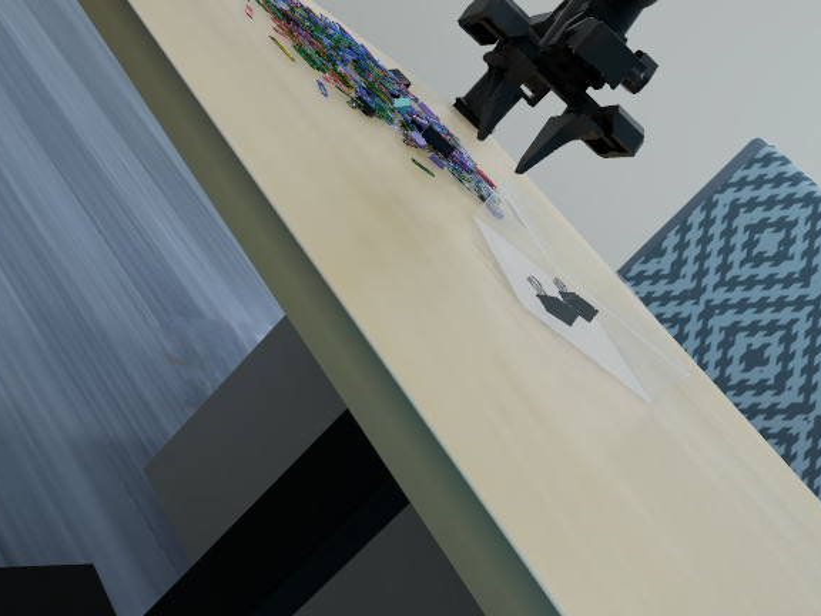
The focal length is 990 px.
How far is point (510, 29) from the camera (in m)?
0.807
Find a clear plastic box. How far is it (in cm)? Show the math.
Position in the image: (530, 238)
Edge pixels: (477, 210), (676, 380)
Span in the image = sqrt((676 - 477)**2 + (380 - 210)**2) = 262 px
Real span ~ 20.4 cm
Depth = focal length * real span / span in the image = 990 * 20.4 / 262 = 77.1 cm
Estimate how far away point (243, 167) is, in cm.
46.9
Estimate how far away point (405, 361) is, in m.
0.430
